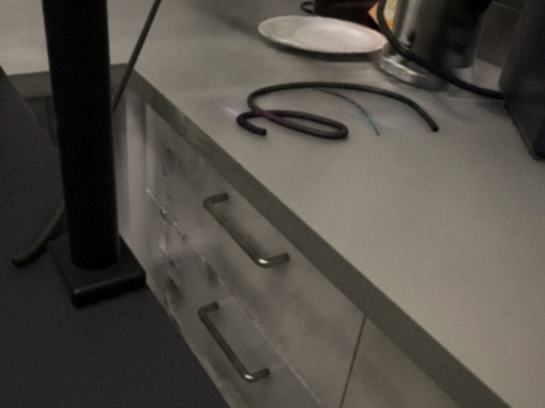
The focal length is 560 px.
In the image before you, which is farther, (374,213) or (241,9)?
(241,9)

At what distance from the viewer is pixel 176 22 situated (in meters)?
1.053

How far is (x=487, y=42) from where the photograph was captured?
3.396ft

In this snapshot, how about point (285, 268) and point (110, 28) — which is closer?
point (285, 268)

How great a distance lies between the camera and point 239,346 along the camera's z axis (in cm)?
79.5

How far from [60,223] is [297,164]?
1.117 ft

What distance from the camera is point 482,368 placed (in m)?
0.403

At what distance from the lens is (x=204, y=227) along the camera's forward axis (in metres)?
0.811

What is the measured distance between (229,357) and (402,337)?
0.348 metres

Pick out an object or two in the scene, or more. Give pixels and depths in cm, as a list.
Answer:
- white plate (364, 37): 106.7 cm
- drawer (235, 345): 80.7 cm

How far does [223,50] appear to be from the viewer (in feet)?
3.090

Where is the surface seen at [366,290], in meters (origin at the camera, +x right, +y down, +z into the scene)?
(0.081, 0.074, 0.480)

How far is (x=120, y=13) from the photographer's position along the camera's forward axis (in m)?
1.063

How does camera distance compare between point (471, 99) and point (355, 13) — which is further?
point (355, 13)

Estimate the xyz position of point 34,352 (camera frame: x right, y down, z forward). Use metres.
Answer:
(-0.111, 0.070, 0.261)

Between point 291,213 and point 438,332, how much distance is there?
7.38 inches

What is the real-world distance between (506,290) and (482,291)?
2.3cm

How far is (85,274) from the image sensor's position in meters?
0.293
